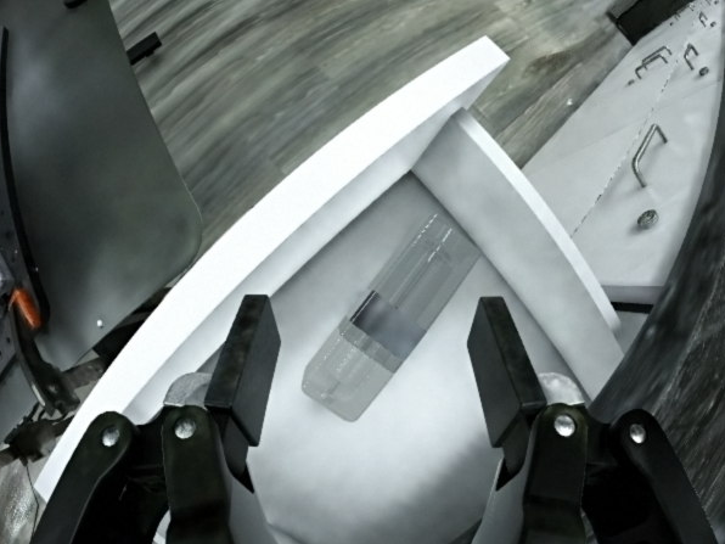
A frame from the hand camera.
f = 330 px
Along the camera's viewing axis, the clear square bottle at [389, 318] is 21 centimetres out.
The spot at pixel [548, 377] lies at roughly 7 centimetres from the camera.
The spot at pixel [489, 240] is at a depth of 24 centimetres.
